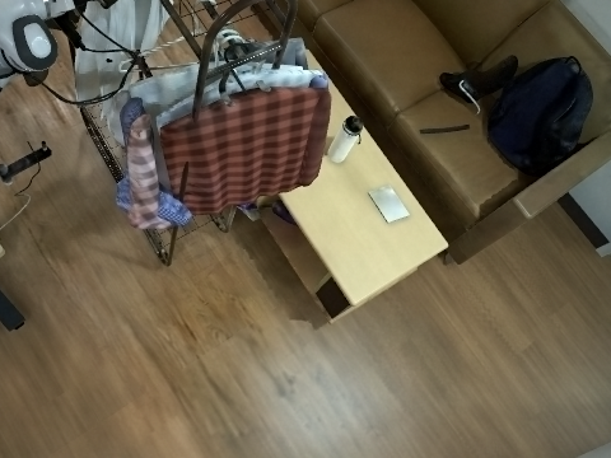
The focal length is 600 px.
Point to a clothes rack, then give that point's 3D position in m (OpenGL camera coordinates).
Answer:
(238, 8), at (-0.127, 0.419, -1.127)

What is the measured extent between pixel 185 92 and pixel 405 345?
168.5 cm

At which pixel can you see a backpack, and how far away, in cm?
(560,107), 242.2 cm

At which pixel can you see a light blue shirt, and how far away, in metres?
[303,75], 1.482 metres

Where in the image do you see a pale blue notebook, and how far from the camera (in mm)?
(385, 205), 2414 mm

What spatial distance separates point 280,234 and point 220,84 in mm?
1310

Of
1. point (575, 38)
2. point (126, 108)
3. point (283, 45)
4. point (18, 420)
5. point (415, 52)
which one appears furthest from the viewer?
point (415, 52)

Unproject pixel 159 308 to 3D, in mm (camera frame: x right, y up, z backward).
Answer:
(-619, -338, -2515)

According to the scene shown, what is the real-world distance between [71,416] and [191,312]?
612 mm

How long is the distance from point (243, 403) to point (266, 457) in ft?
0.749

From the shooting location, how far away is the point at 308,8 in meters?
2.749

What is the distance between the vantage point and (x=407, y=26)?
2.824 metres

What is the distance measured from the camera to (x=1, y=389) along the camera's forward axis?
2260 mm

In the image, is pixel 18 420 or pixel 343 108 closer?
pixel 18 420

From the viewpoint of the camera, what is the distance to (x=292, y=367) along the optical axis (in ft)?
8.390

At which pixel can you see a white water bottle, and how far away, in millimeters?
(344, 141), 2295 millimeters

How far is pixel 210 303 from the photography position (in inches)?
101.35

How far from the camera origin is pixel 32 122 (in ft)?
8.803

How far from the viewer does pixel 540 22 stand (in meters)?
2.572

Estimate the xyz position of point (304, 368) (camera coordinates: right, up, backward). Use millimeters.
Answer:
(-3, -601, -2568)

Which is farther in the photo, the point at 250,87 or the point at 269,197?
the point at 269,197

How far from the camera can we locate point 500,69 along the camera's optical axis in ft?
8.334
